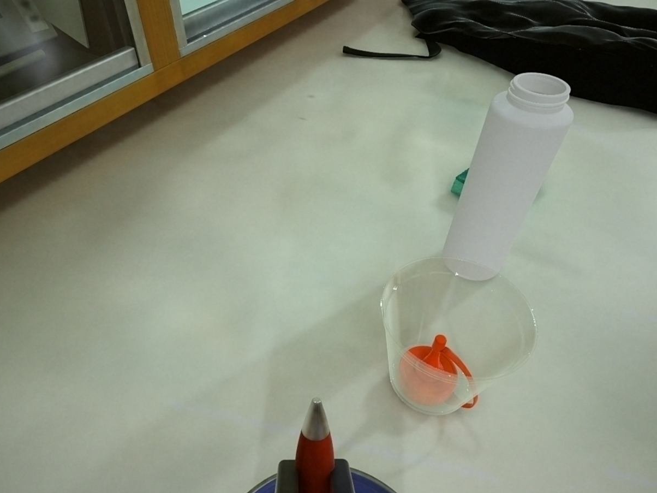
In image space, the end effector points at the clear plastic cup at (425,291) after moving up.
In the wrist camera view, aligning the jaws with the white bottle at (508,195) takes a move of 143 mm to the right and 131 mm up.
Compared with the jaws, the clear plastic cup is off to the right.
